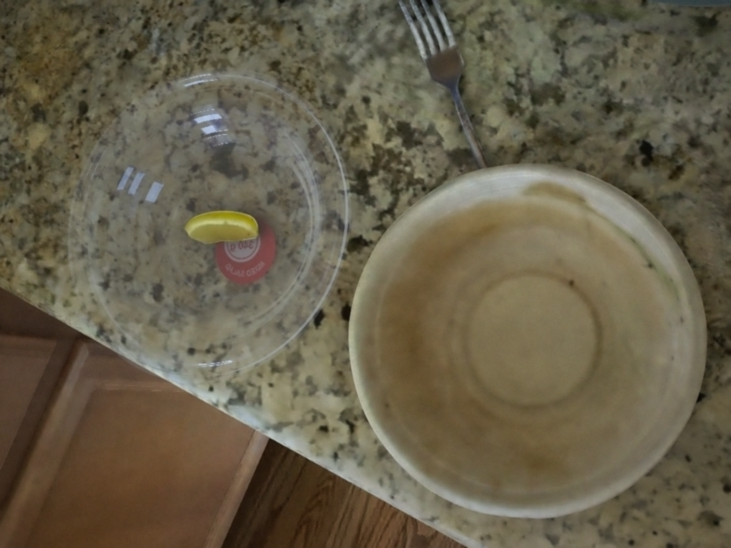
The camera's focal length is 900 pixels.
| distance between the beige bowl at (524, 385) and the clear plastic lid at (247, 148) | 26.9 cm |
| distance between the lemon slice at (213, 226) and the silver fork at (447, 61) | 20.4 cm |
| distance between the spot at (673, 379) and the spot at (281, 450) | 118.7 cm |
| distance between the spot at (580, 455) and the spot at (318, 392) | 18.5 cm |
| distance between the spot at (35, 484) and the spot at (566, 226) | 69.4 cm |
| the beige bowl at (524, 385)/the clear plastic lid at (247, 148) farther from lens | the clear plastic lid |
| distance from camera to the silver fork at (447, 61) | 62.7 cm |
